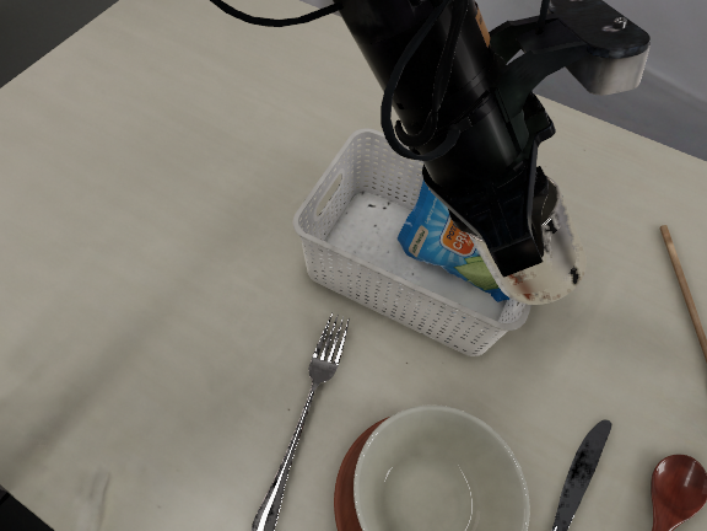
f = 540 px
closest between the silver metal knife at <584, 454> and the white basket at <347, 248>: silver metal knife
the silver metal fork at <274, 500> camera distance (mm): 448
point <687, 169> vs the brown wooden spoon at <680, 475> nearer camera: brown wooden spoon at <680, 475>
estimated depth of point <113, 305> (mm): 533
